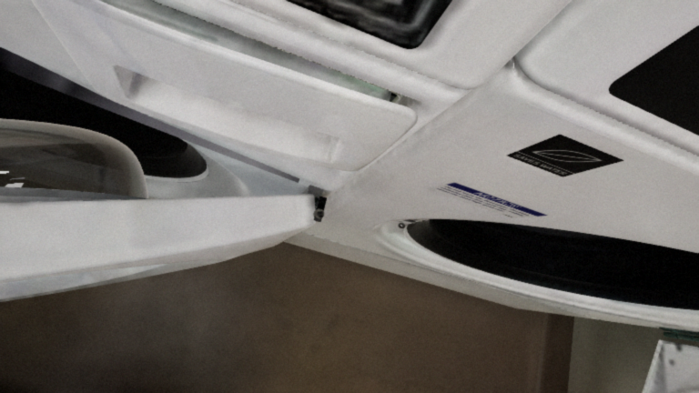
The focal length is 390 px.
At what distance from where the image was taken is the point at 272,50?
0.148 metres

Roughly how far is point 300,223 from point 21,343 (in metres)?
0.883

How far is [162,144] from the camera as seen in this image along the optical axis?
1.846 feet

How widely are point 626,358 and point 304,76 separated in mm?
1111

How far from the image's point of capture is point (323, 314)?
0.996m

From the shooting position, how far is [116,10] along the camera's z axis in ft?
0.402

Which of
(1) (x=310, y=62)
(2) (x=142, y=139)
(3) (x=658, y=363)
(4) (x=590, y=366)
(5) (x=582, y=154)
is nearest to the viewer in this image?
(1) (x=310, y=62)

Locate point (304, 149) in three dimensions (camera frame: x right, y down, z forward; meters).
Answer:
(-0.025, -0.026, 0.214)

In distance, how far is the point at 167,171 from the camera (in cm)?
52.7

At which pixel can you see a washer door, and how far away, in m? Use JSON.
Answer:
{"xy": [86, 203], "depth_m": 0.211}

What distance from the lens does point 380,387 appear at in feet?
3.294

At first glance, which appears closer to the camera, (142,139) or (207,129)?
(207,129)

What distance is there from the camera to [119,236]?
21.8cm

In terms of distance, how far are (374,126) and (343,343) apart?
36.54 inches

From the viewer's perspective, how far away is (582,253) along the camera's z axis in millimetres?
707

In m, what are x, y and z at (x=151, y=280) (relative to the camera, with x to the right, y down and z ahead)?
(-0.454, 0.193, 0.903)

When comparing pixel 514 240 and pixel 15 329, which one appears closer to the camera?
pixel 514 240

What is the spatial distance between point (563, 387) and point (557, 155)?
1.122m
